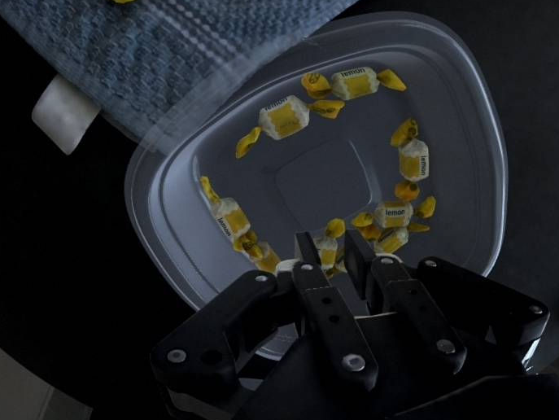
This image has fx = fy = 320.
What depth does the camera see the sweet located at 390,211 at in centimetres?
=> 18.7
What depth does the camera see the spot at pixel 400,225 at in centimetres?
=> 19.3
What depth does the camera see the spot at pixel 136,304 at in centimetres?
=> 23.4
